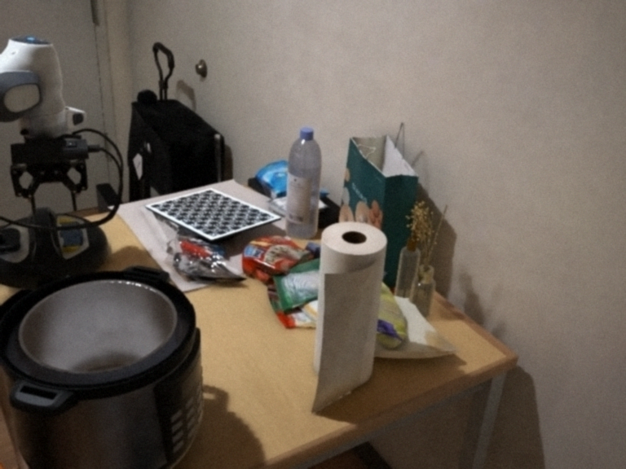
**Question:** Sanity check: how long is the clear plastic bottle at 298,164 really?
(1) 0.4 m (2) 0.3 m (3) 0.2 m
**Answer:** 2

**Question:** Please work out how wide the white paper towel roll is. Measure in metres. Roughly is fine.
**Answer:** 0.1 m

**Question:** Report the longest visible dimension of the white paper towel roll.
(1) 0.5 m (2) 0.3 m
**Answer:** 2

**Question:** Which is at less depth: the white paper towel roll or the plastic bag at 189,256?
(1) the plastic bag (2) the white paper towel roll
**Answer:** 2

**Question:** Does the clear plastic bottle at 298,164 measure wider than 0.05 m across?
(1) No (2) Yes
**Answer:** 2

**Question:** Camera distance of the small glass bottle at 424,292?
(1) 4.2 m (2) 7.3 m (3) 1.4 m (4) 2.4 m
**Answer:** 3

